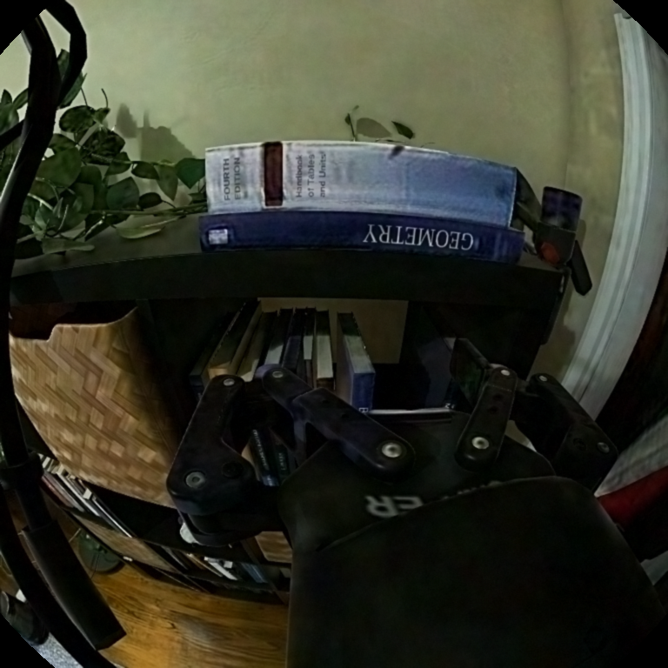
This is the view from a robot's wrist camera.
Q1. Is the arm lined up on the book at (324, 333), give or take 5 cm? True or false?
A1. False

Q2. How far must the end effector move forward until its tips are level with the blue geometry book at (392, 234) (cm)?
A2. Around 6.2 cm to go.

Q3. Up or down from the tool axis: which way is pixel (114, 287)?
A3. It's up in the gripper's frame.

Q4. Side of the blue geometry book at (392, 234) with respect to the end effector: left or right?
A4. Right, judging by the image.

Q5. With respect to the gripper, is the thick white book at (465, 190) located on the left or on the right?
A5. right

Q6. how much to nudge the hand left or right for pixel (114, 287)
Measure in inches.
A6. Roughly 8.8 in to the left for pixel (114, 287).

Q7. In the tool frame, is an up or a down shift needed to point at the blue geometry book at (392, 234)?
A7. Shift up.

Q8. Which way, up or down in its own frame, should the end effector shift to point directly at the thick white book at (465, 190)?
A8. Move the gripper up.

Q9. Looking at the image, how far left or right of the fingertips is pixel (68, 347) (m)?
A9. 0.289 m to the left.

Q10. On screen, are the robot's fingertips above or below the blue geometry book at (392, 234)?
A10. In the image, the robot's fingertips are below the blue geometry book at (392, 234).

